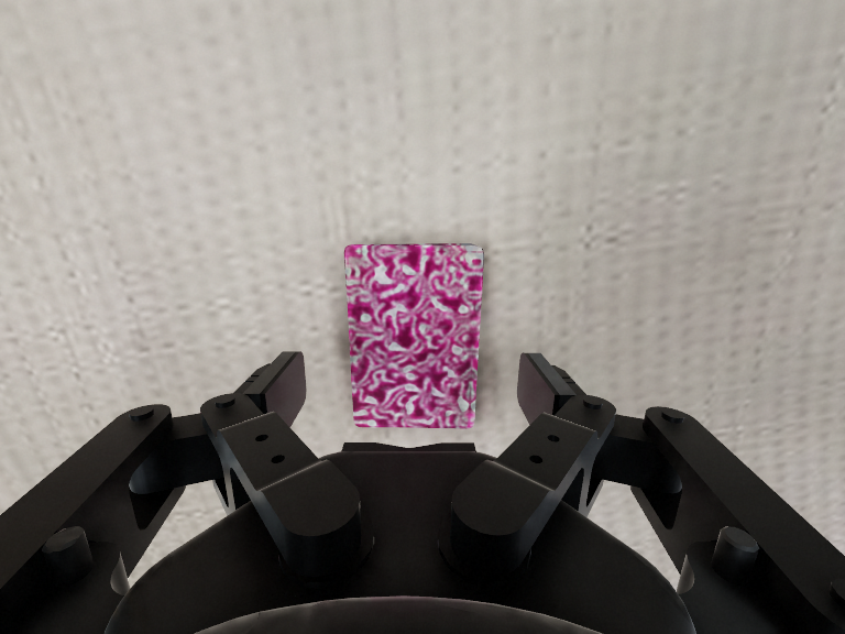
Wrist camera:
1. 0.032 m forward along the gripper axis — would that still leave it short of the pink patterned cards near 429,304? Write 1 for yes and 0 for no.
0
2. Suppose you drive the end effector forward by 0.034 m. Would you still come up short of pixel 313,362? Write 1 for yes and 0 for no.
0
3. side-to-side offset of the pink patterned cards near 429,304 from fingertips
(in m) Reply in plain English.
My estimate is 0.008 m right.
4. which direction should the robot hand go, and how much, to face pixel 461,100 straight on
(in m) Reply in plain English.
Move 0.020 m right and 0.104 m up to align with pixel 461,100.
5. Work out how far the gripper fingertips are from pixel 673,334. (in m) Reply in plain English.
Something like 0.125 m.
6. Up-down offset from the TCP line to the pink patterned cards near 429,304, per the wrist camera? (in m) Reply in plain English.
Around 0.023 m up, I think.
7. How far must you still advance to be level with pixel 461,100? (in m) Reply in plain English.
Approximately 0.022 m.
